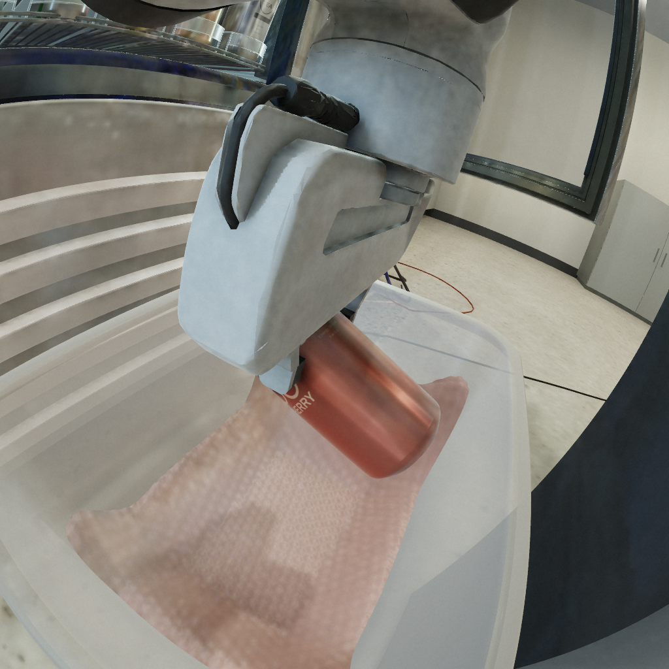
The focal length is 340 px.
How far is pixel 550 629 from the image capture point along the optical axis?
0.299ft

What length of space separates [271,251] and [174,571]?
1.190 feet

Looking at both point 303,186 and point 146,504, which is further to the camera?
point 146,504

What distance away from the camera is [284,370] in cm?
16.4

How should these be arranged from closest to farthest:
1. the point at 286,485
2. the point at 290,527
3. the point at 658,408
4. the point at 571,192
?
the point at 658,408
the point at 290,527
the point at 286,485
the point at 571,192

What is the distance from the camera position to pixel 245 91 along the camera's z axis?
0.357 m

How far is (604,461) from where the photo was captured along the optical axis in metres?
0.133

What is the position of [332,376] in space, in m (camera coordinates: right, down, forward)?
(-0.001, 0.023, 0.180)

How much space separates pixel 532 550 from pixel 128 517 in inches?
13.65

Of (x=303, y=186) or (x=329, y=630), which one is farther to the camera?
(x=329, y=630)

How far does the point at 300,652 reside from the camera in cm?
20.6

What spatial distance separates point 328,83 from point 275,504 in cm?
42.4

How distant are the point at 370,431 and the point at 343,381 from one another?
32 mm

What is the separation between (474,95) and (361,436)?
0.178m

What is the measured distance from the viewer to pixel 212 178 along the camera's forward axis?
8.5 cm

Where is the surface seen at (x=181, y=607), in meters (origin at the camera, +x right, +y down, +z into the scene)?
(-0.134, 0.239, 0.206)

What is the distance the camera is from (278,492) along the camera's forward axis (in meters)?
0.401

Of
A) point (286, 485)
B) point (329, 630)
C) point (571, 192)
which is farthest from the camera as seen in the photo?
point (571, 192)

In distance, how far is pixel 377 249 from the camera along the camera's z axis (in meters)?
0.173

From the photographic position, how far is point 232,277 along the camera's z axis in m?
0.089

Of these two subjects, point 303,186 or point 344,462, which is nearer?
point 303,186

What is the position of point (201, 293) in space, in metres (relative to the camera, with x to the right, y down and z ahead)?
(-0.040, -0.012, 0.095)

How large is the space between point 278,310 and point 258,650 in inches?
12.04
